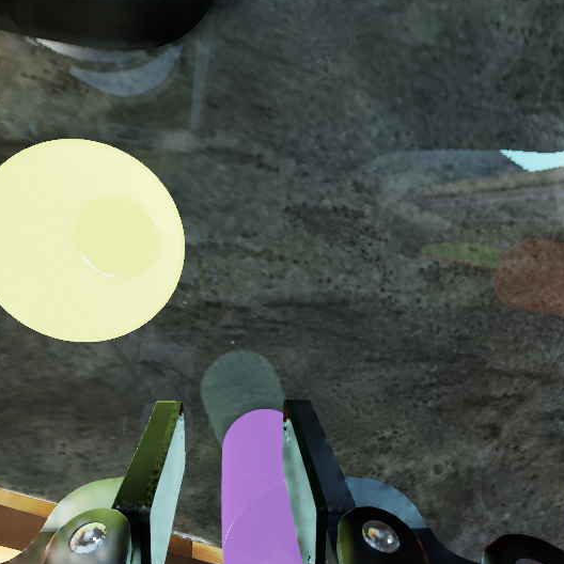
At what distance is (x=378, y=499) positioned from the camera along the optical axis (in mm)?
67

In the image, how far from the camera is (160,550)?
6.2 cm

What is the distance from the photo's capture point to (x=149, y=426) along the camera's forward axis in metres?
0.07

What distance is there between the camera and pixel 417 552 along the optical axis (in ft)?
0.17

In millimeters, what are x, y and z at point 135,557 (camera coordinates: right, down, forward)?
(-26, 44, 49)

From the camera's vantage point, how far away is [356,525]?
0.05 meters

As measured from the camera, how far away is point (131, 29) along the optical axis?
172mm

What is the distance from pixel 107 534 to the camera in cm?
4.5

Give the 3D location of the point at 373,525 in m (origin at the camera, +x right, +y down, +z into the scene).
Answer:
(0.011, 0.037, 0.053)

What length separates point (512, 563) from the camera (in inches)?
2.02

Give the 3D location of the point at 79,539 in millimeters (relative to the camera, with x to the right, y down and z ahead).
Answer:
(-31, 37, 43)

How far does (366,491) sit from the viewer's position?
0.223ft
